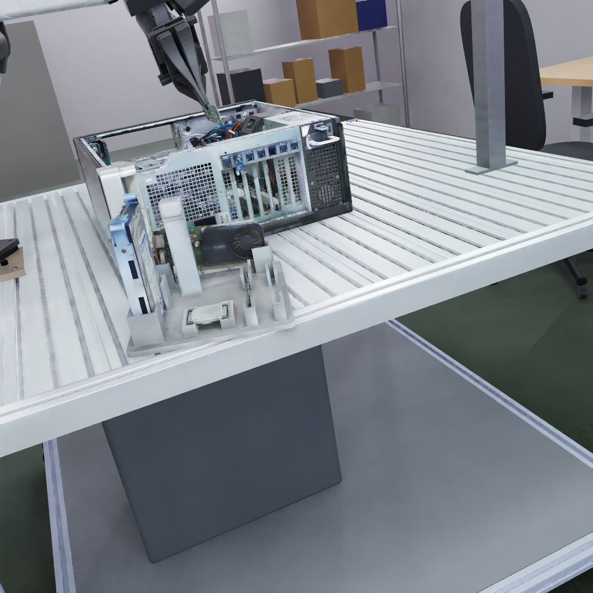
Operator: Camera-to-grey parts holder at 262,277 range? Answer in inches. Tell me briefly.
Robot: The grey parts holder at 262,277 sits about 36.3 in away.
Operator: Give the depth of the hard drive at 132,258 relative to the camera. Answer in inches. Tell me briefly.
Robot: Roughly 29.3 in.
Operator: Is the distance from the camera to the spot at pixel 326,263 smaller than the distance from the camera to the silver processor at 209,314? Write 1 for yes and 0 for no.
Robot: 0
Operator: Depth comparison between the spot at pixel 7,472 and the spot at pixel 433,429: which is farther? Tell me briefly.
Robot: The spot at pixel 7,472 is the farther one.
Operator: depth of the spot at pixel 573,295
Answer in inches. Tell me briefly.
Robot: Its depth is about 97.7 in.
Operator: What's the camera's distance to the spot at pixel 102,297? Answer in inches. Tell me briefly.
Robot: Depth: 38.1 in.
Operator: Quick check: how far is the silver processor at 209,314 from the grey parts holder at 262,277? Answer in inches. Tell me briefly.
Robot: About 5.8 in.
